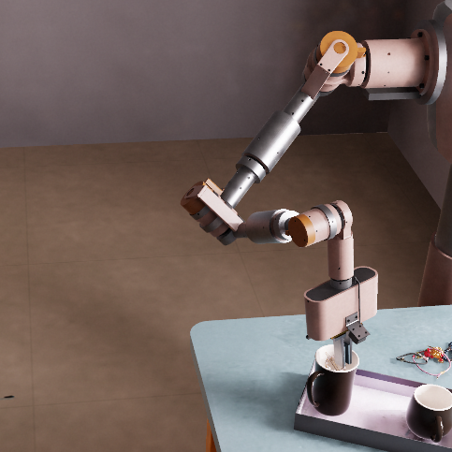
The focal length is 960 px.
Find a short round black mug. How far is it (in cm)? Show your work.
Position in the image: (435, 415)
Opposite edges: (422, 437), (440, 386)
Size in pixels = sqrt((440 - 422)**2 + (437 - 386)**2) = 54 px
True size ~ 10.0 cm
Distance from the camera = focal length * true size / size in pixels = 960 * 10.0 / 54 = 177.8 cm
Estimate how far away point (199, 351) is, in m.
1.958
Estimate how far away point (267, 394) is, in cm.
185.1
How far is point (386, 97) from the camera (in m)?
1.921
